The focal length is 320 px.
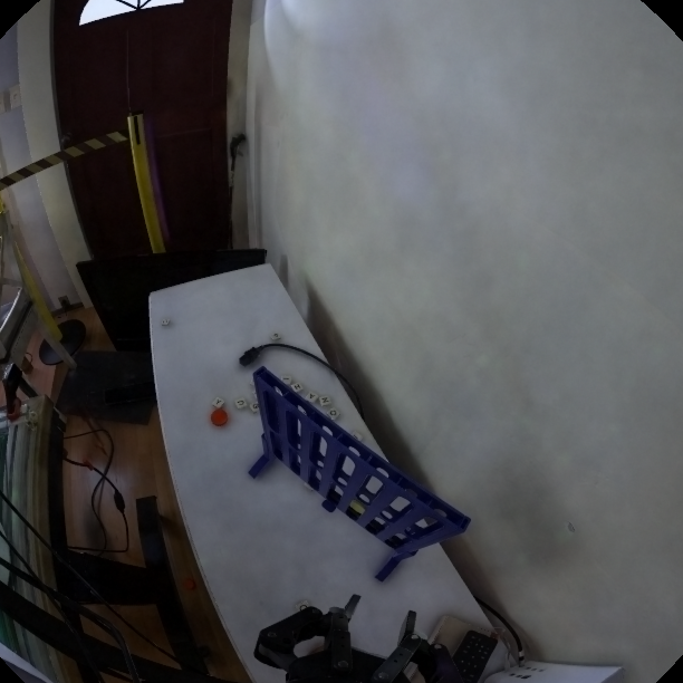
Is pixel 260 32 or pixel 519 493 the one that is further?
pixel 260 32

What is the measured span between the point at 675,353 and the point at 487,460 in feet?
0.916

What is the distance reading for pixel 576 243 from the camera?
207 mm

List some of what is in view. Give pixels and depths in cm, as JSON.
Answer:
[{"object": "blue game board", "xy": [280, 410], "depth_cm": 32.4}, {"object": "black power cable", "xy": [247, 358], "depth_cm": 61.7}]

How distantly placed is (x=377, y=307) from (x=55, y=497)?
665 mm

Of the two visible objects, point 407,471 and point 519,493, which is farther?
point 407,471

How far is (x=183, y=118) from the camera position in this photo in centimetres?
111.0

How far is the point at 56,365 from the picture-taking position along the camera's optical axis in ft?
3.966

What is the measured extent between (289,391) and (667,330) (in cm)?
34.2

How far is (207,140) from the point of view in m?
1.250

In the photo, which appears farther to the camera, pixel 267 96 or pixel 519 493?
pixel 267 96

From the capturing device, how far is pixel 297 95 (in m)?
0.641

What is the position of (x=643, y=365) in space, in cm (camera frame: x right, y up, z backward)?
(23.7, -1.7, -16.8)

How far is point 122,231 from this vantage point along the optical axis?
4.444 feet

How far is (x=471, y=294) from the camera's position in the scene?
0.343 m

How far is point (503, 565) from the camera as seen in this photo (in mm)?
349

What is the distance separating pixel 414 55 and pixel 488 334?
1.221 ft

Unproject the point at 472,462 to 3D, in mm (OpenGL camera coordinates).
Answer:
(185, -170, -398)
